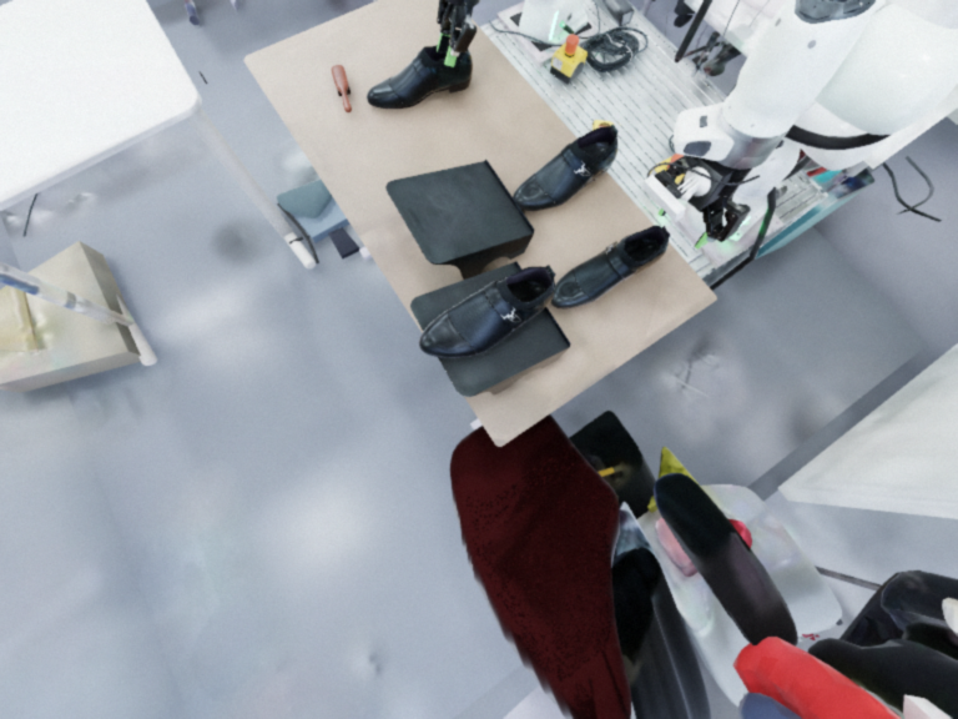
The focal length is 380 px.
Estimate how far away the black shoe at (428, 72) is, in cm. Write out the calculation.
Actual size ≈ 26.4 cm
Edges: (368, 92), (471, 59)
Apparent size = √((471 - 368)² + (92 - 59)²) = 108 px
Depth = focal length × actual size / apparent size = 380 × 26.4 / 108 = 92.9 cm
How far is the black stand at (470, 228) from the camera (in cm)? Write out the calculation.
Actual size ≈ 22.5 cm
Edges: (437, 171), (490, 262)
Apparent size = √((490 - 437)² + (262 - 171)²) = 105 px
Depth = focal length × actual size / apparent size = 380 × 22.5 / 105 = 81.4 cm
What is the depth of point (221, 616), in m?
1.440
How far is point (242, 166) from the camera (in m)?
1.433
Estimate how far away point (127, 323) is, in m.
1.669
